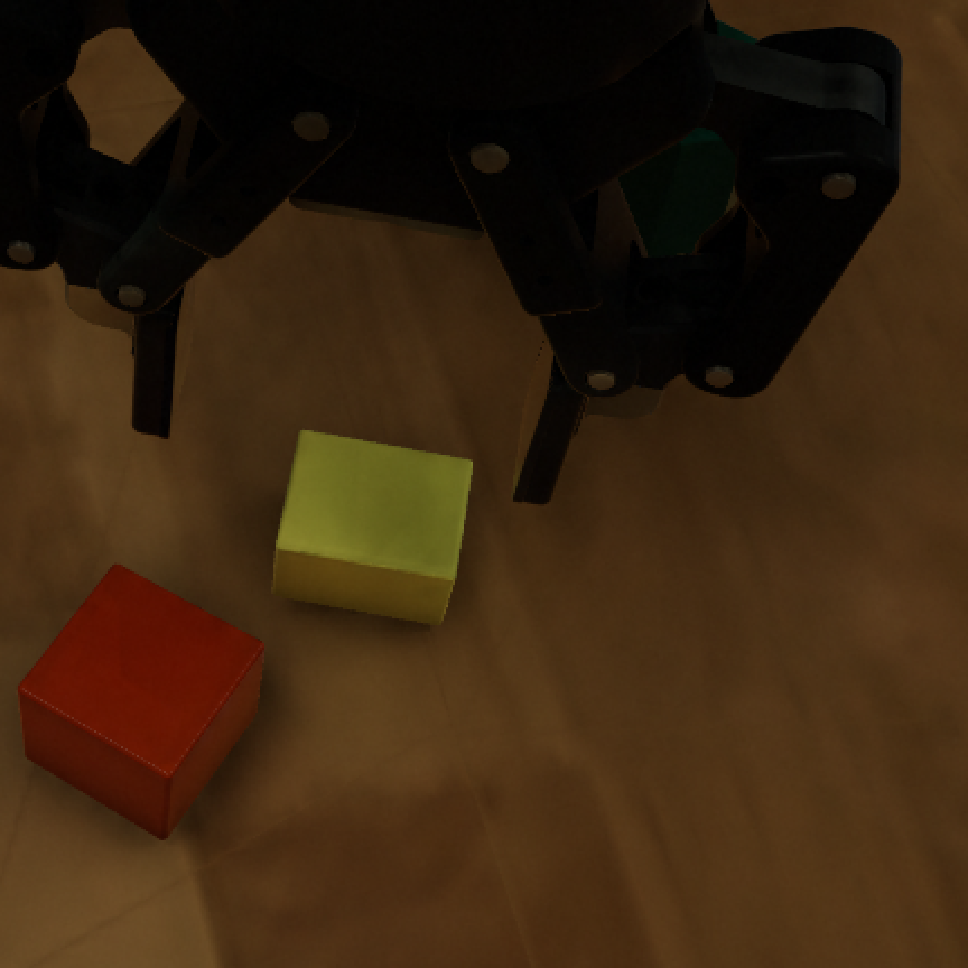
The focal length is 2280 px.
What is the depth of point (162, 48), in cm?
32.6
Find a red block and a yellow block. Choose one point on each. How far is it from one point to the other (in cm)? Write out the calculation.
Red block: at (140, 684), depth: about 40.5 cm
Yellow block: at (366, 523), depth: about 42.7 cm
Offset across the image: about 5.0 cm
Depth offset = 42.7 - 40.5 = 2.2 cm
Total distance = sqrt(offset across the image^2 + depth offset^2) = sqrt(5.0^2 + 2.2^2) = 5.5 cm
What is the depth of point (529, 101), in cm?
29.0
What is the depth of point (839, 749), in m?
0.44
